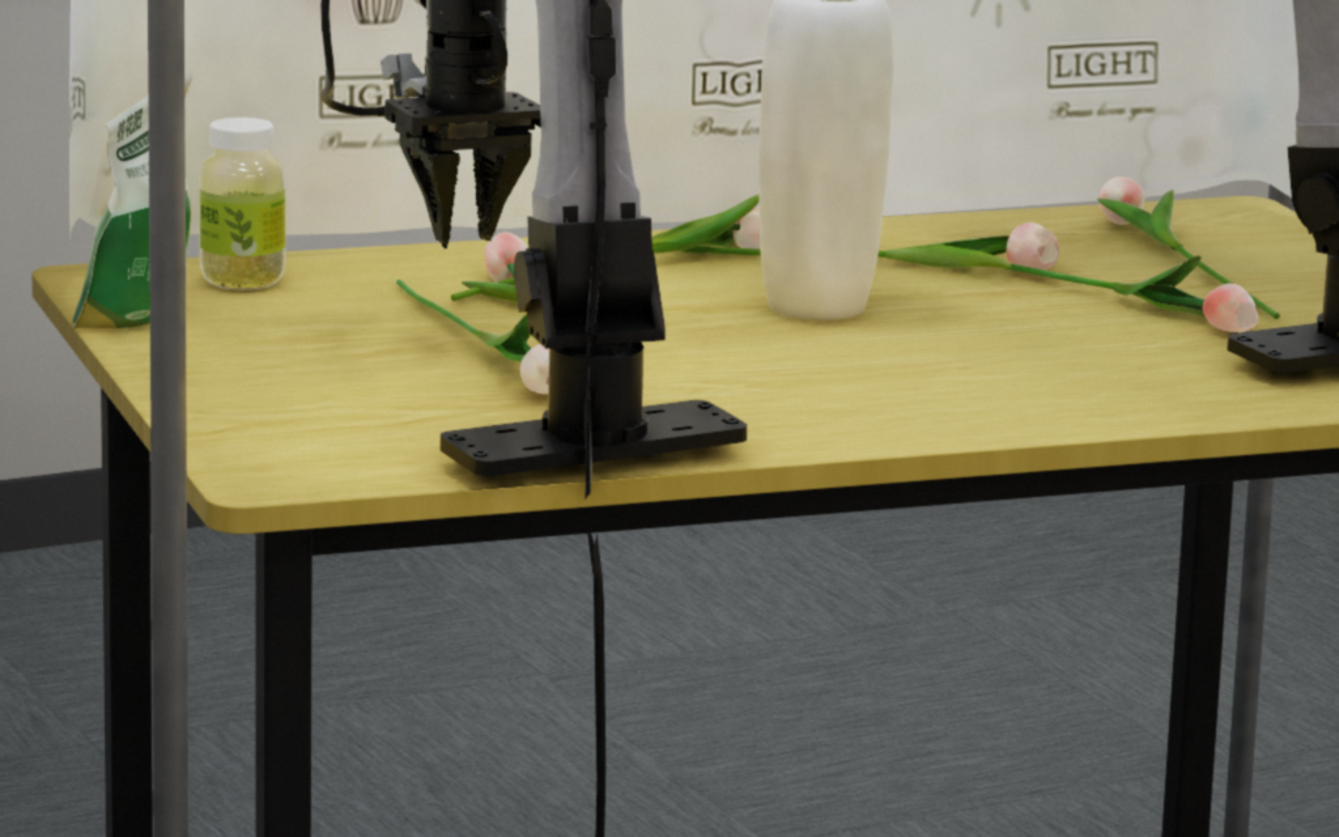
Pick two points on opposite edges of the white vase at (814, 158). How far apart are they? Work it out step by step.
Real size ≈ 9.6 cm
Opposite edges: (758, 156), (888, 161)
Size in the image = √((888 − 758)² + (161 − 156)²) = 130 px
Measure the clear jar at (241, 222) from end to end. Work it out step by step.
Real size ≈ 10.3 cm
Opposite edges: (241, 152), (241, 289)
Size in the image = 289 − 152 = 137 px
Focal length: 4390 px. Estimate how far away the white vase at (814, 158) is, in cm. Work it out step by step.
Distance = focal length × real size / size in the image = 4390 × 9.6 / 130 = 324.2 cm
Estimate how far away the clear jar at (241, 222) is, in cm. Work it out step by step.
Distance = focal length × real size / size in the image = 4390 × 10.3 / 137 = 330.1 cm
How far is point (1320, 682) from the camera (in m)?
4.667
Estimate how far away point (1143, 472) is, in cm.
306.0
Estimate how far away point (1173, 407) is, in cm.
306.6
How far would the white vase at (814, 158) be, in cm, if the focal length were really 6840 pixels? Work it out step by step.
Distance = focal length × real size / size in the image = 6840 × 9.6 / 130 = 505.1 cm
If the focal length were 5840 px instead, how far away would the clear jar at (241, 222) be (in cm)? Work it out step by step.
Distance = focal length × real size / size in the image = 5840 × 10.3 / 137 = 439.1 cm
